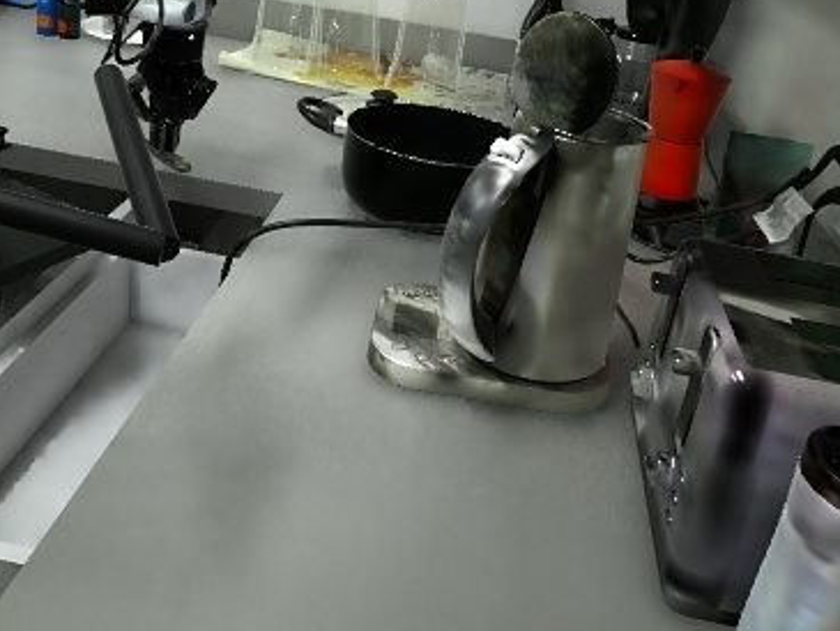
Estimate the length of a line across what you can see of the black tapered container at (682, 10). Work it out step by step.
Actual size ≈ 17.8 cm
Edges: (626, 2), (727, 17)
Size in pixels = sqrt((727 - 626)^2 + (17 - 2)^2) = 102 px
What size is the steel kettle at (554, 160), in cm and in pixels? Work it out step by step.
Actual size ≈ 32.0 cm
Edges: (506, 376), (587, 16)
Size in pixels = sqrt((587 - 506)^2 + (376 - 16)^2) = 369 px
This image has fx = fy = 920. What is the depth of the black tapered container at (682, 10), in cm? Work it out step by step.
Distance = focal length * actual size / size in pixels = 920 * 17.8 / 102 = 160.5 cm
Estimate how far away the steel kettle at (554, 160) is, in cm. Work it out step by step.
Distance = focal length * actual size / size in pixels = 920 * 32.0 / 369 = 79.8 cm
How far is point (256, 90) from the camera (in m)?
1.617
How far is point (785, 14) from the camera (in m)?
1.373
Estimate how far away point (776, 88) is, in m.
1.352
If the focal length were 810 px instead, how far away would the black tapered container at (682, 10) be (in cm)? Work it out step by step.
Distance = focal length * actual size / size in pixels = 810 * 17.8 / 102 = 141.4 cm
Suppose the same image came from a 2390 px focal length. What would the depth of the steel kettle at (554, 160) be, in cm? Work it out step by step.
Distance = focal length * actual size / size in pixels = 2390 * 32.0 / 369 = 207.3 cm
